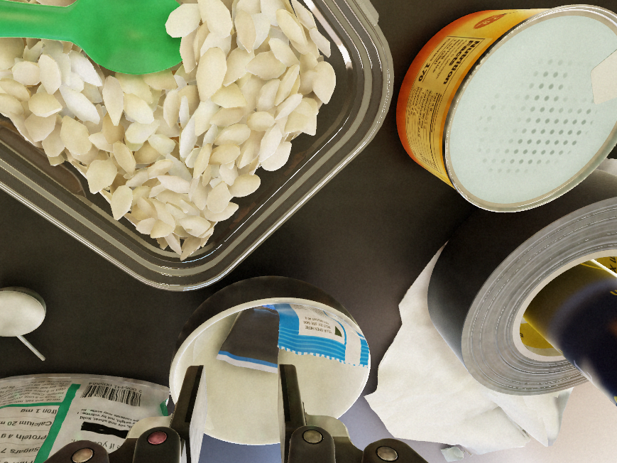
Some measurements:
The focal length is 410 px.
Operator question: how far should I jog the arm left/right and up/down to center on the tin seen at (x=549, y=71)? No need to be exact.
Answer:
You'd go 13cm to the right and 12cm up.
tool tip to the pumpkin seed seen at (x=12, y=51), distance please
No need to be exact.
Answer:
The fingertips are 16cm from the pumpkin seed seen at (x=12, y=51).
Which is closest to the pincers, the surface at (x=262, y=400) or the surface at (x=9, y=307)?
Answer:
Pretty sure it's the surface at (x=262, y=400).
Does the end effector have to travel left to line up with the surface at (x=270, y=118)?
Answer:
nope
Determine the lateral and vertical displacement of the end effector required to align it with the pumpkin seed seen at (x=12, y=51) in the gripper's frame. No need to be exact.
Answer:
To line the gripper up with the pumpkin seed seen at (x=12, y=51) in its own frame, it should move 9cm to the left and 12cm up.
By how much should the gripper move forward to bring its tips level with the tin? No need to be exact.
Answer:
It's 5cm.
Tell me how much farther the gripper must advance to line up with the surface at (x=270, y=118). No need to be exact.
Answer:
5cm or so.
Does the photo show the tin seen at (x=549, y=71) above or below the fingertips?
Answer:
In the photo, the tin seen at (x=549, y=71) is above the fingertips.
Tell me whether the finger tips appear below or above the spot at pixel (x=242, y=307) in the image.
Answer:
The finger tips appear below the spot at pixel (x=242, y=307) in the image.
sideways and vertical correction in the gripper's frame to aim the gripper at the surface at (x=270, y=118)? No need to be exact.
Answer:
The in-plane displacement from the gripper axis to the surface at (x=270, y=118) amounts to 1cm to the right and 10cm up.
